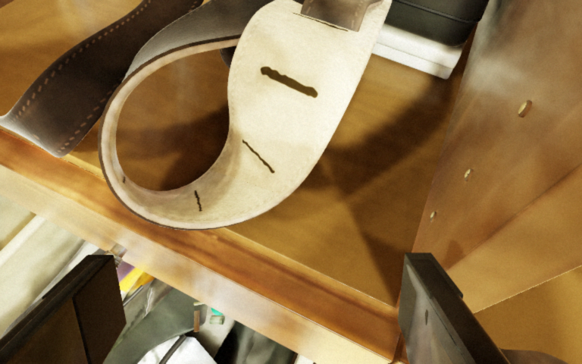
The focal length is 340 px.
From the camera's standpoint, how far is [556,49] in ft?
0.290

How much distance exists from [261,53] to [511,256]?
0.351ft

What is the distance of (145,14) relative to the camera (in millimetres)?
172

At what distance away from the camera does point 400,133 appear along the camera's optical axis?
20.2cm

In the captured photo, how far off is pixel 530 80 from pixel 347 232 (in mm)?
96

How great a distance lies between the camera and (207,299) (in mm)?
245

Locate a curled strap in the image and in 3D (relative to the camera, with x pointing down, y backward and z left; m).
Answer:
(294,48), at (-0.053, -0.133, -0.001)

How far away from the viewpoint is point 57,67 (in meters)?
0.138

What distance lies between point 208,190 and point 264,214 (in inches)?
1.19

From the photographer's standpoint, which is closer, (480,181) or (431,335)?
(431,335)

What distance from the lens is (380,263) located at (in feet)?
0.516

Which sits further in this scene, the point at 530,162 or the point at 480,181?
the point at 480,181

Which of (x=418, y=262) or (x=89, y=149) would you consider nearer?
(x=418, y=262)

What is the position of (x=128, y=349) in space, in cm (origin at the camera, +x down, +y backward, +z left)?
(15.6, -31.3, 15.2)

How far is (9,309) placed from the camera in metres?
0.333

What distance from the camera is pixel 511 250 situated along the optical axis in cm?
8.2

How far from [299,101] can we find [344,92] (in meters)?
0.018

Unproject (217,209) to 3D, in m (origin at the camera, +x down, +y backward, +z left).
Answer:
(0.012, -0.141, 0.031)
